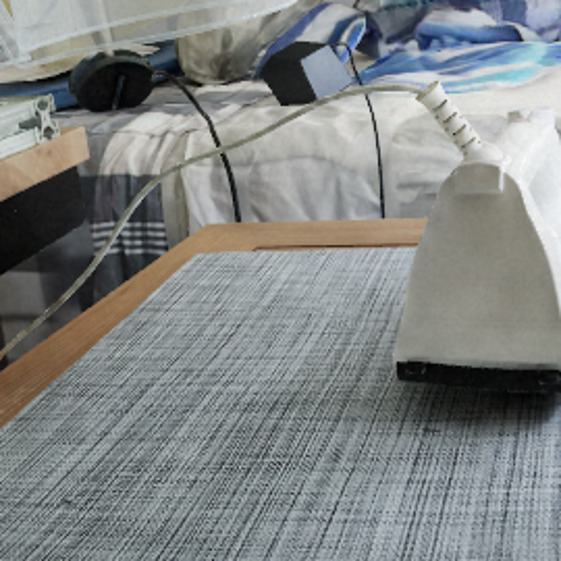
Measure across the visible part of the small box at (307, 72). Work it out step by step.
Real size ~ 10.3 cm
Opposite edges: (274, 95), (336, 54)
Size in pixels = sqrt((336 - 274)**2 + (95 - 54)**2) = 74 px
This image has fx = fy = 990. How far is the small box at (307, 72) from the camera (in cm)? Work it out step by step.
Depth = focal length * real size / size in pixels = 990 * 10.3 / 74 = 137.8 cm
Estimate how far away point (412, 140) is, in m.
1.107
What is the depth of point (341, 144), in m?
1.132
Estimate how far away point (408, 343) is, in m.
0.491
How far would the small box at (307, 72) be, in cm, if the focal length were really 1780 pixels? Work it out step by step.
Depth = focal length * real size / size in pixels = 1780 * 10.3 / 74 = 247.8 cm
